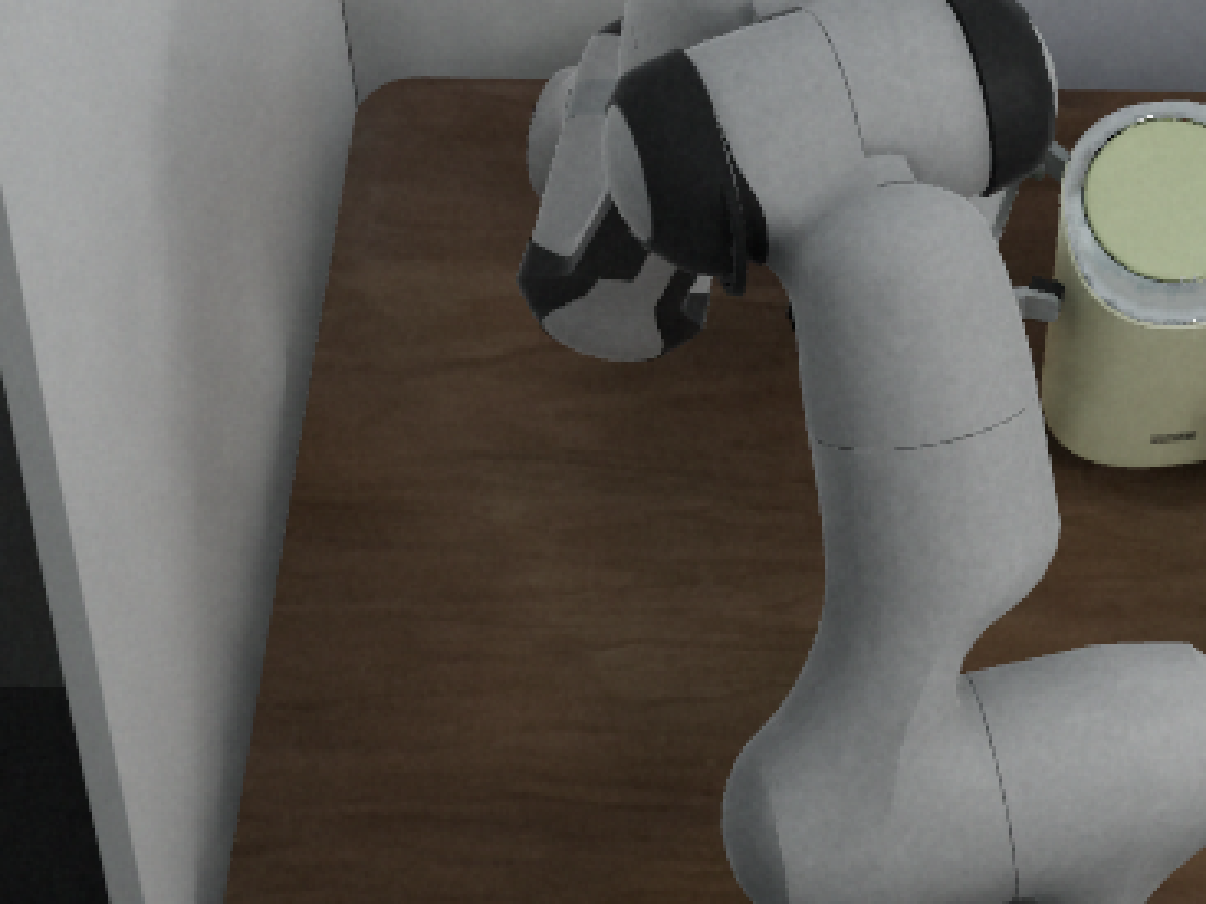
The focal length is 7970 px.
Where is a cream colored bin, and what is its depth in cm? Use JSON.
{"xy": [1122, 396], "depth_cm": 421.0}
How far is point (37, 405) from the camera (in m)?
3.71
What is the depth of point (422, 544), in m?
4.26
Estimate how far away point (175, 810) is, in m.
4.06
